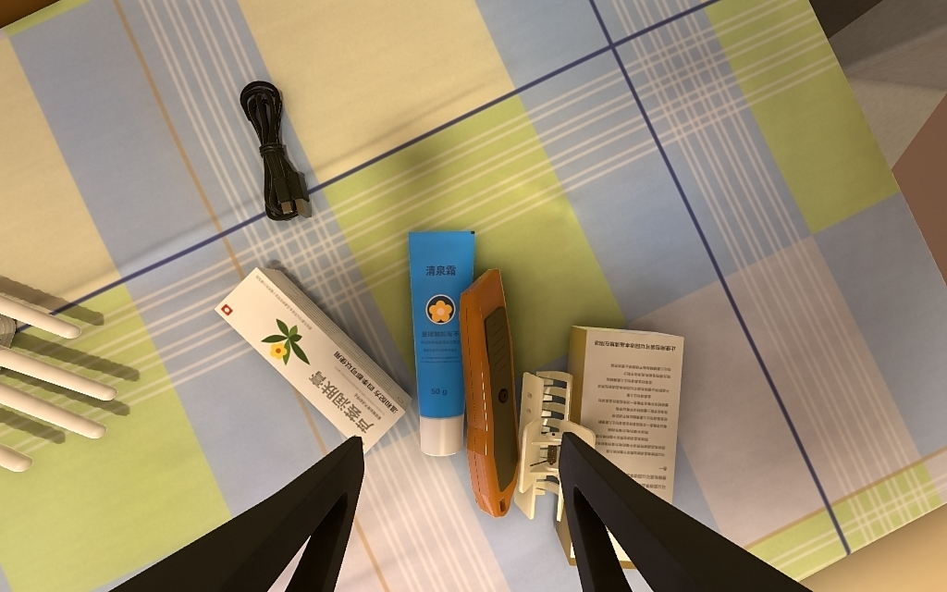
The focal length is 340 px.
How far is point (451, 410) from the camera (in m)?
0.210
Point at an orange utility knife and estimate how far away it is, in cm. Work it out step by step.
Position in the image: (482, 365)
Endpoints: (480, 276), (497, 516)
Size in pixels = √((497 − 480)² + (516 − 276)²) = 241 px
True size ≈ 14.5 cm
Depth = focal length × true size ÷ size in pixels = 340 × 14.5 ÷ 241 = 20.5 cm
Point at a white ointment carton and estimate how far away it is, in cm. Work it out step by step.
Position in the image: (251, 306)
Endpoints: (240, 283), (390, 428)
Size in pixels = √((390 − 240)² + (428 − 283)²) = 209 px
True size ≈ 12.6 cm
Depth = focal length × true size ÷ size in pixels = 340 × 12.6 ÷ 209 = 20.5 cm
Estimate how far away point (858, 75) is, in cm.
45.3
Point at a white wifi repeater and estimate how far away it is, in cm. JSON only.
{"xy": [24, 312], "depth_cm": 20.8}
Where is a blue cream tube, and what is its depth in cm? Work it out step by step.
Position in the image: (433, 329)
Endpoints: (441, 231), (441, 456)
Size in pixels = 456 − 231 = 225 px
True size ≈ 14.2 cm
Depth = focal length × true size ÷ size in pixels = 340 × 14.2 ÷ 225 = 21.5 cm
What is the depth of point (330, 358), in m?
0.209
